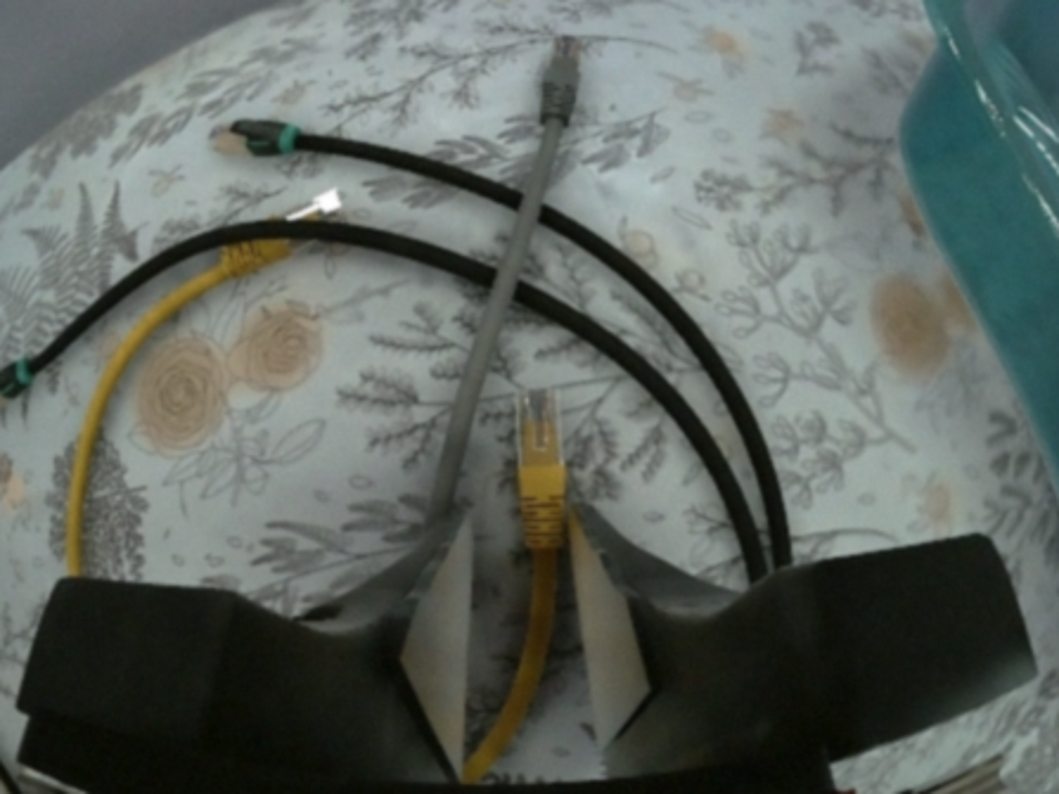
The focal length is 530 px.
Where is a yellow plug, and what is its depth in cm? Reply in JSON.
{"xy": [536, 489], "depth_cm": 14.3}
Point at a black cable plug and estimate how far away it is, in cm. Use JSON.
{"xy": [13, 380], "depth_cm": 14.6}
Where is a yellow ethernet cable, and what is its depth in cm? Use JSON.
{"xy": [136, 335], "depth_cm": 14.7}
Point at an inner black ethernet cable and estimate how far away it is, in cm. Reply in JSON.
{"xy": [339, 231], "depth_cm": 14.3}
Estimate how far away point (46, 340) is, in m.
0.16
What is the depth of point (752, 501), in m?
0.15
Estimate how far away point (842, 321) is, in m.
0.16
